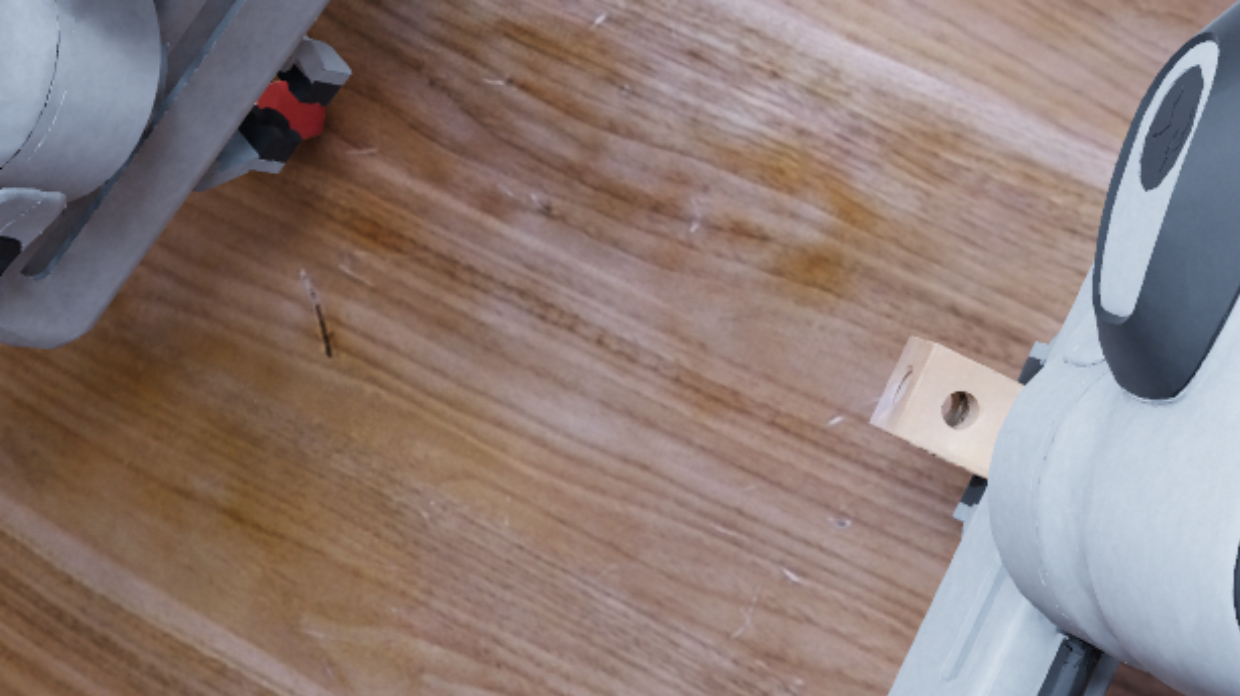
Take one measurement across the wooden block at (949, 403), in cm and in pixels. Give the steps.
Real span ≈ 3.0 cm
Opposite edges: (927, 451), (971, 359)
Span in the image = √((971 - 927)² + (451 - 359)²) = 102 px
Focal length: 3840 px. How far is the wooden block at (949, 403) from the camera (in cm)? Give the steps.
Distance = focal length × real span / span in the image = 3840 × 3.0 / 102 = 112.9 cm
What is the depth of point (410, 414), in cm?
135.2
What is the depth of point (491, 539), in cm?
132.1
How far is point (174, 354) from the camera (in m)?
1.414
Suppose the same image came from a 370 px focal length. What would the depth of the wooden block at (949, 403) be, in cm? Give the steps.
Distance = focal length × real span / span in the image = 370 × 3.0 / 102 = 10.9 cm
